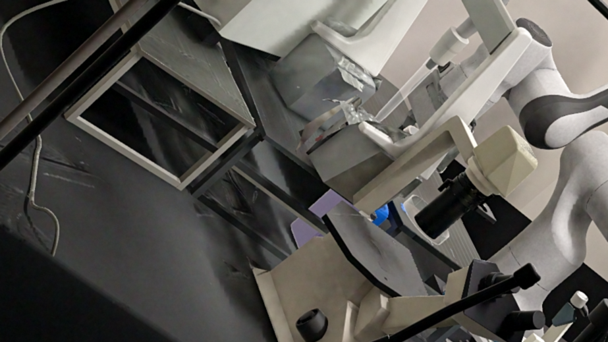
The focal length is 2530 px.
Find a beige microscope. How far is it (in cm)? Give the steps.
Position in the image: (338, 300)
Edges: (264, 302), (531, 173)
Apparent size = √((531 - 264)² + (302 - 173)²) = 297 px
Real size ≈ 44.5 cm
Depth = focal length × real size / apparent size = 2530 × 44.5 / 297 = 379.1 cm
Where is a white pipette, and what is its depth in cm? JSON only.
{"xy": [456, 35], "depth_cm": 384.0}
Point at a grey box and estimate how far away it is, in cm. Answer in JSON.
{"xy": [331, 55], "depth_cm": 391.4}
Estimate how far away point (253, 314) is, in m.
3.669
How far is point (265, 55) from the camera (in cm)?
402.0
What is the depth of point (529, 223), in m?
4.879
